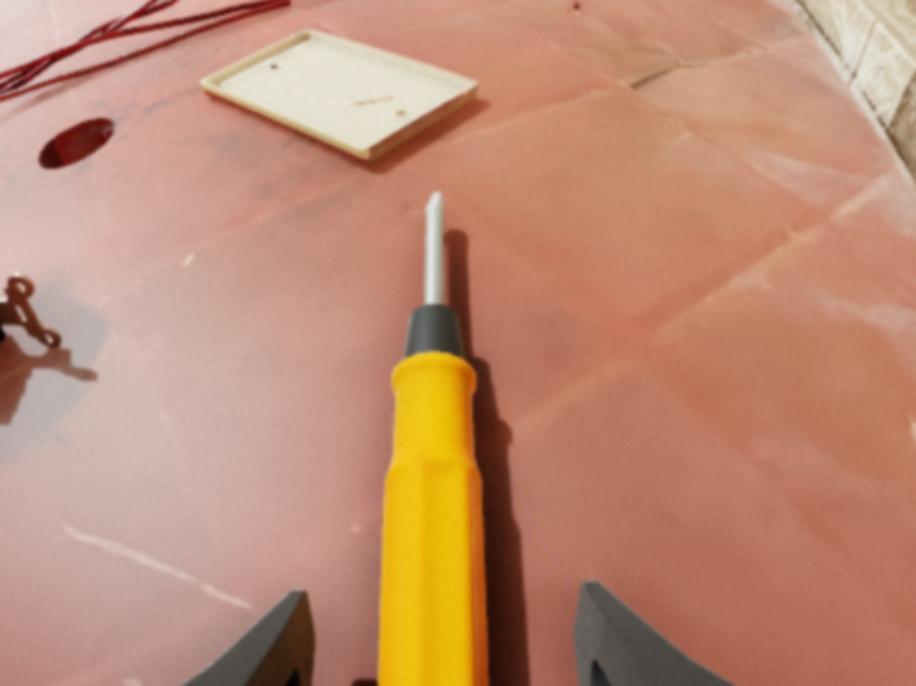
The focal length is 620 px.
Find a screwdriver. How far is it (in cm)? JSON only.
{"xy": [417, 634], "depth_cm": 10.5}
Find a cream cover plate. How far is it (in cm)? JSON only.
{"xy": [310, 59], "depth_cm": 27.7}
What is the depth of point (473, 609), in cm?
11.1
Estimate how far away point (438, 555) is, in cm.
11.6
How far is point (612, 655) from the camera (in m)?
0.08
